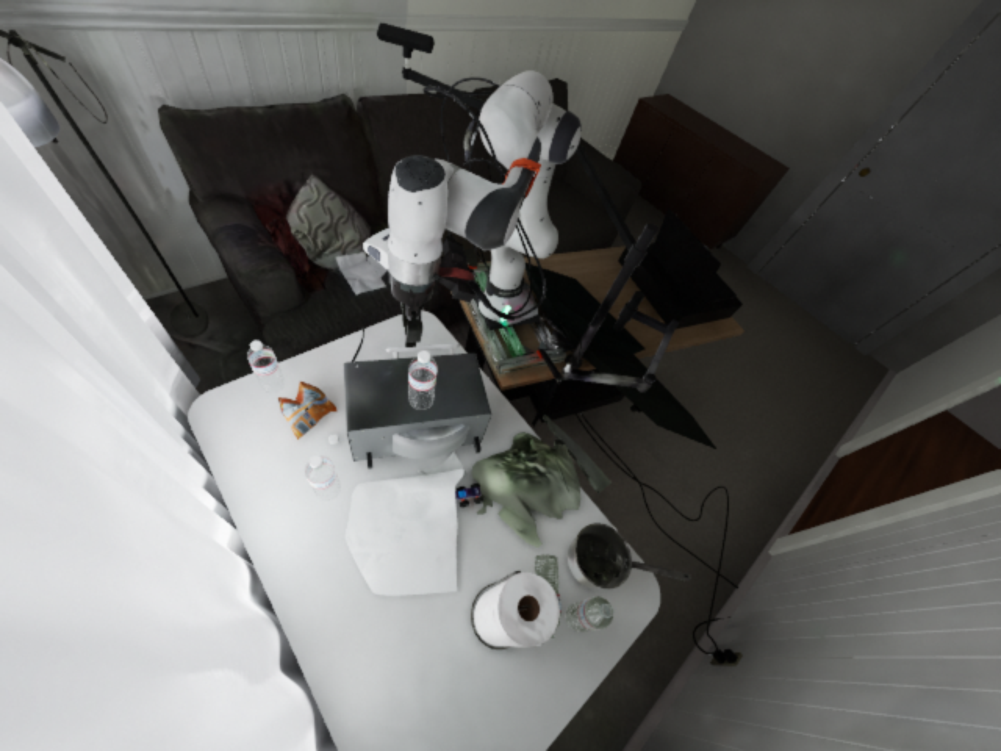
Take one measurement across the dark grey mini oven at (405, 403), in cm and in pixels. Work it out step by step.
Actual size ≈ 35.4 cm
Edges: (345, 413), (486, 392)
Size in pixels = √((486 − 345)² + (413 − 392)²) = 143 px
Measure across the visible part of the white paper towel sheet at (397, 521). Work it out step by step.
Actual size ≈ 27.5 cm
Edges: (349, 517), (456, 527)
Size in pixels = √((456 − 349)² + (527 − 517)²) = 107 px
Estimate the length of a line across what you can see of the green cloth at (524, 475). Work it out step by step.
Actual size ≈ 24.6 cm
Edges: (504, 452), (562, 517)
Size in pixels = √((562 − 504)² + (517 − 452)²) = 87 px
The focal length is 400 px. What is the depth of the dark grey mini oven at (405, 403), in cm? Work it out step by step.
Depth = focal length × actual size / size in pixels = 400 × 35.4 / 143 = 99.0 cm
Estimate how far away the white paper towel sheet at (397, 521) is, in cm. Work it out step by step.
Depth = focal length × actual size / size in pixels = 400 × 27.5 / 107 = 102.8 cm
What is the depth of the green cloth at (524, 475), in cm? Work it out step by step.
Depth = focal length × actual size / size in pixels = 400 × 24.6 / 87 = 113.1 cm
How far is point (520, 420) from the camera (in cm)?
128.7
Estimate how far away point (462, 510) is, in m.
1.09
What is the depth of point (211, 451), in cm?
104.6
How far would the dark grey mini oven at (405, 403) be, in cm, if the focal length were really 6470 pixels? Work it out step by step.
Depth = focal length × actual size / size in pixels = 6470 × 35.4 / 143 = 1601.7 cm
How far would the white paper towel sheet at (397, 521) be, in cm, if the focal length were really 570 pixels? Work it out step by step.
Depth = focal length × actual size / size in pixels = 570 × 27.5 / 107 = 146.5 cm
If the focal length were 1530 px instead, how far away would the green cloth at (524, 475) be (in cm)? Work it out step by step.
Depth = focal length × actual size / size in pixels = 1530 × 24.6 / 87 = 432.6 cm
